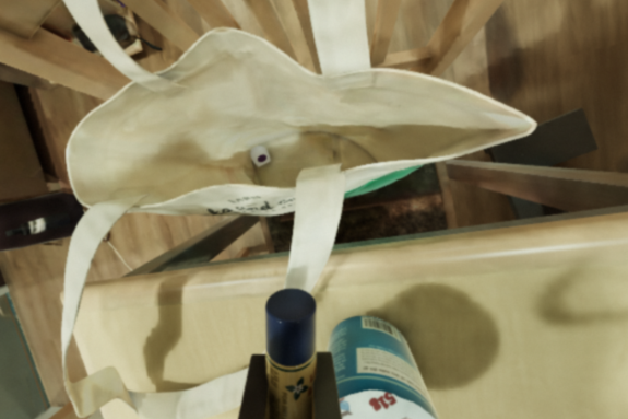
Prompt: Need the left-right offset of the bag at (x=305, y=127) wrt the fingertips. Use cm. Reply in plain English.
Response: Relative to the jaws, the side-to-side position of the bag at (x=305, y=127) is 1.7 cm to the right.

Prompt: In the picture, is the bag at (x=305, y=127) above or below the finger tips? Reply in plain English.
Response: In the picture, the bag at (x=305, y=127) is above the finger tips.

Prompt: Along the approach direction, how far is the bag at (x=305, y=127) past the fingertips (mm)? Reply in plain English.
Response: Depth-wise, along the approach, the bag at (x=305, y=127) lies in front of the fingers by 419 mm.

